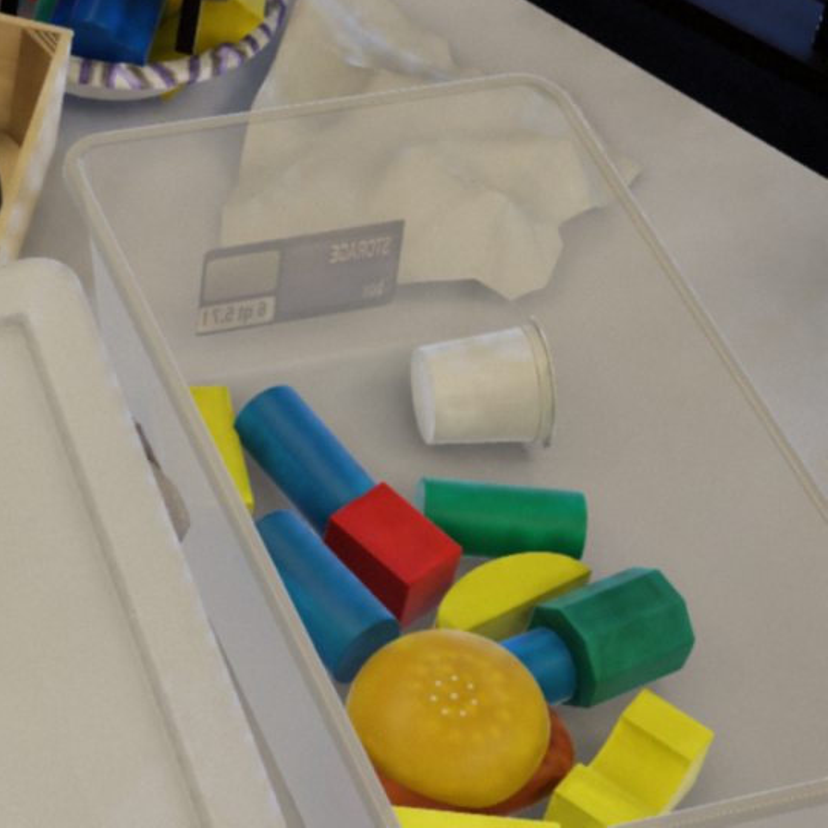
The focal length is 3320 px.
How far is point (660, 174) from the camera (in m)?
1.40
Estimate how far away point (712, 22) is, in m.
2.57
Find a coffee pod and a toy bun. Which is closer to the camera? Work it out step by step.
Coffee pod: pixel (508, 400), depth ≈ 124.7 cm
Toy bun: pixel (494, 730), depth ≈ 113.0 cm
Compare the depths: 113.0 < 124.7
Answer: toy bun
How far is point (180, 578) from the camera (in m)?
1.13
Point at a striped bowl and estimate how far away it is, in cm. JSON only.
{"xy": [106, 82], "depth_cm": 134.8}
